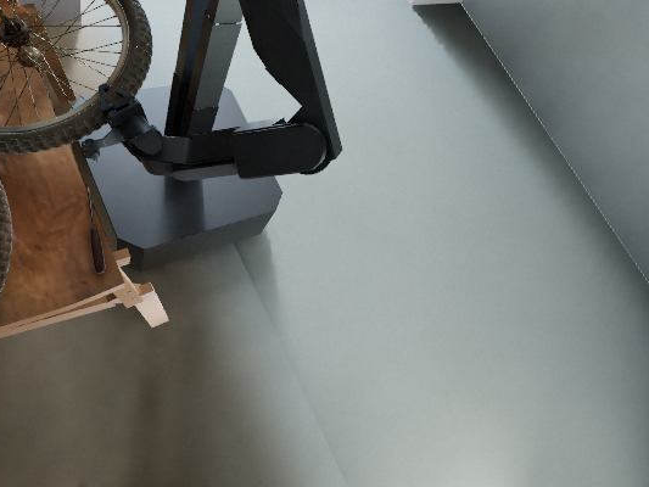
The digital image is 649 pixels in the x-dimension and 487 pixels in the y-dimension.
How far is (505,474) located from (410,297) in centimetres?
81.4

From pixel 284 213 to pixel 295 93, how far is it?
4.119 feet

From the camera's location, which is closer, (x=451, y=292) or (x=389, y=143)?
(x=451, y=292)

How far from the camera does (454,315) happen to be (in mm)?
2133

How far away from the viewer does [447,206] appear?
2399 millimetres

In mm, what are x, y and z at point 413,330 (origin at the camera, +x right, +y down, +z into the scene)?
(389, 380, 2012)

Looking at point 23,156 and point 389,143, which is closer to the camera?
point 23,156

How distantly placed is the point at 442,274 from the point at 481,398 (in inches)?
22.63

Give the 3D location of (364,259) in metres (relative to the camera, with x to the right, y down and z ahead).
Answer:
(0.180, 0.073, 2.061)

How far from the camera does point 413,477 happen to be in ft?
5.737

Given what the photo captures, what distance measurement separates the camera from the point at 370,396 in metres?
1.812

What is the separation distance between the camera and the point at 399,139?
2.461 m

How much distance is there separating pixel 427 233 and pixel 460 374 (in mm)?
679

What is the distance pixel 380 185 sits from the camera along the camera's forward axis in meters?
2.275

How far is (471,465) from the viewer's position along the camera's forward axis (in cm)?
186.4

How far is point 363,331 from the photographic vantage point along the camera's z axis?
1.914 m

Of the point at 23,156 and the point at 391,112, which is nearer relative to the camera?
the point at 23,156
